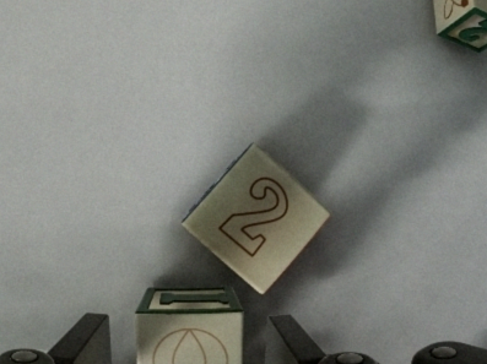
How much space is there between your fingertips and the surface at (x=3, y=327)? Reply in plain English.
=> I estimate 3.0 inches.
